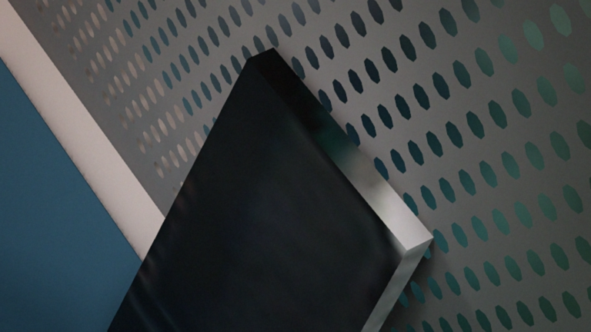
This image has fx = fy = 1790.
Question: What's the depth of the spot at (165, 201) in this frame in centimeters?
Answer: 57

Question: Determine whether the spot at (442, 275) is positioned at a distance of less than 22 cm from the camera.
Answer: no

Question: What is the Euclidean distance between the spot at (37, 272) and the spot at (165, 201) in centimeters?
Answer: 5

